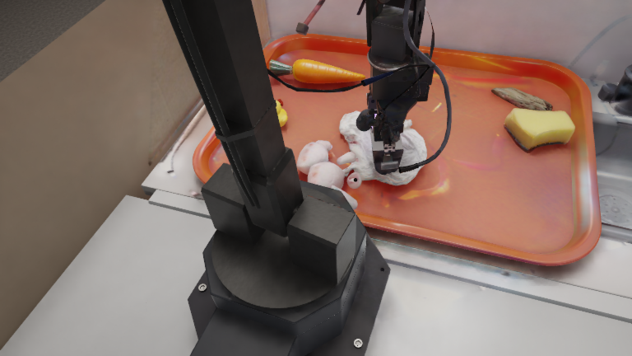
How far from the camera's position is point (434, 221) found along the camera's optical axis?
44.0cm

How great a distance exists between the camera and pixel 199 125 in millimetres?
565

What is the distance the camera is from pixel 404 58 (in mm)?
396

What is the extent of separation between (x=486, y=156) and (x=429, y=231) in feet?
0.43

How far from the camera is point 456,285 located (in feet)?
1.34

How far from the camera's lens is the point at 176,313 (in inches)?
16.05

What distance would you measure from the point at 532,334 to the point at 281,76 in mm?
418

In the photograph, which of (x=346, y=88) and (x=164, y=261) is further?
(x=164, y=261)

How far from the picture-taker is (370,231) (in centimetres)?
44.5

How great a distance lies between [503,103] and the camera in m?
0.55

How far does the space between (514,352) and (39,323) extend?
410 millimetres

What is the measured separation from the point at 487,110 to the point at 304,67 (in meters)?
0.23

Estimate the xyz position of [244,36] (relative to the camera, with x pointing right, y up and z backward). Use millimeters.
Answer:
(-29, 57, -186)

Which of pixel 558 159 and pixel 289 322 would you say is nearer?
pixel 289 322

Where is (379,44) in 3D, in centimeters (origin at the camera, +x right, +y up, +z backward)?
(5.5, 11.4, -39.2)

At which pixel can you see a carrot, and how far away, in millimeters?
(306,73), 575 millimeters

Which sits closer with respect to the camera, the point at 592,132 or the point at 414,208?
the point at 414,208

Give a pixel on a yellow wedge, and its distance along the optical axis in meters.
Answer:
(521, 128), 0.482 meters

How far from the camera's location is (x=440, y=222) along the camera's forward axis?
1.440ft
